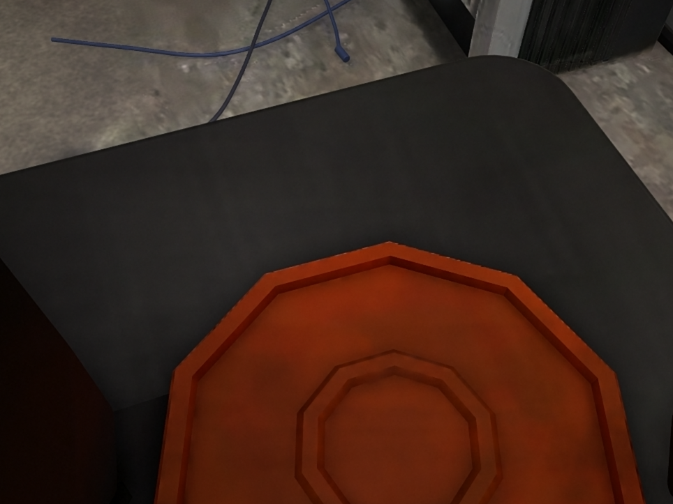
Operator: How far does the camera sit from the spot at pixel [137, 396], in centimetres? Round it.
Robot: 12 centimetres
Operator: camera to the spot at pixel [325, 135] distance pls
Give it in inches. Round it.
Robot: 6 inches
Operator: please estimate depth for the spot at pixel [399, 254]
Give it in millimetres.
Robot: 112 millimetres
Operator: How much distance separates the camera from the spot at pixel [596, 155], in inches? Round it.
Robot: 6 inches
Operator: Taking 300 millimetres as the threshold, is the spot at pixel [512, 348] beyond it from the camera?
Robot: No
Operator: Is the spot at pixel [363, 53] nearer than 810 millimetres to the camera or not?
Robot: No
